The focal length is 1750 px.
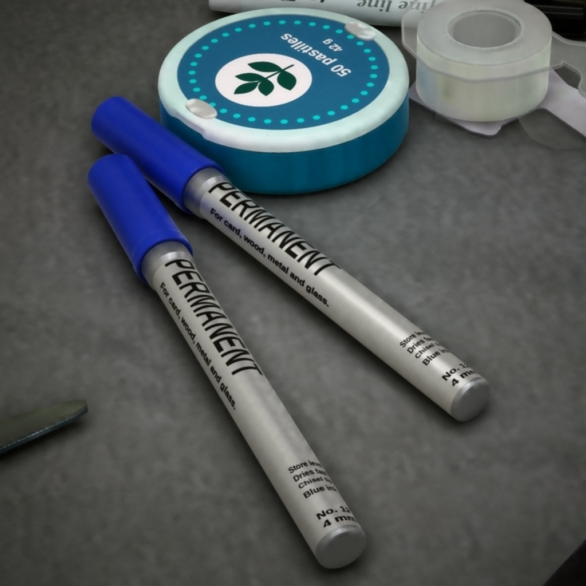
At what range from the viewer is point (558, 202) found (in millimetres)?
526

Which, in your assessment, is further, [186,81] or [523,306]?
[186,81]

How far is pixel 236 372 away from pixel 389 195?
0.344 feet

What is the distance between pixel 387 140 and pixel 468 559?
0.162 meters

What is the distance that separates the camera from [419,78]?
0.566 metres

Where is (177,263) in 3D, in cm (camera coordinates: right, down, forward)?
(-3.2, -0.8, 48.5)

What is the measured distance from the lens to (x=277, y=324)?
0.487 meters

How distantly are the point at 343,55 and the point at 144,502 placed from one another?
0.181 metres

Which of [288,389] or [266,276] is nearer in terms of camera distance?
[288,389]

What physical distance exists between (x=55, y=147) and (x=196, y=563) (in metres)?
0.182

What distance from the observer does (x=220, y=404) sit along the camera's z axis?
46.3 centimetres

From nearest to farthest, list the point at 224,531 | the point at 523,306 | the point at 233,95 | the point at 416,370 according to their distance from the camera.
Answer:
the point at 224,531 < the point at 416,370 < the point at 523,306 < the point at 233,95

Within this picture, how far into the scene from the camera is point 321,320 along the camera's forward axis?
48.8 centimetres

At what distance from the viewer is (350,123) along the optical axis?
0.524 meters

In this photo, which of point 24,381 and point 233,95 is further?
point 233,95

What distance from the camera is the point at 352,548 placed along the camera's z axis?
1.355 ft

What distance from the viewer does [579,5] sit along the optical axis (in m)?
0.590

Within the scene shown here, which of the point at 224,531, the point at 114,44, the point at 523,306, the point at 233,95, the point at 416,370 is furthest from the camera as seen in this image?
the point at 114,44

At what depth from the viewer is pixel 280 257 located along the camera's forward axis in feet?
1.610

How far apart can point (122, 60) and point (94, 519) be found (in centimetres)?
21.1

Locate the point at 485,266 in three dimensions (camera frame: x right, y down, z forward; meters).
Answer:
(0.056, -0.007, 0.505)

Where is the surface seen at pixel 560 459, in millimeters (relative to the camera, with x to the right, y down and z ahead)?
(68, 42, 445)

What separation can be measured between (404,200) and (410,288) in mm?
42
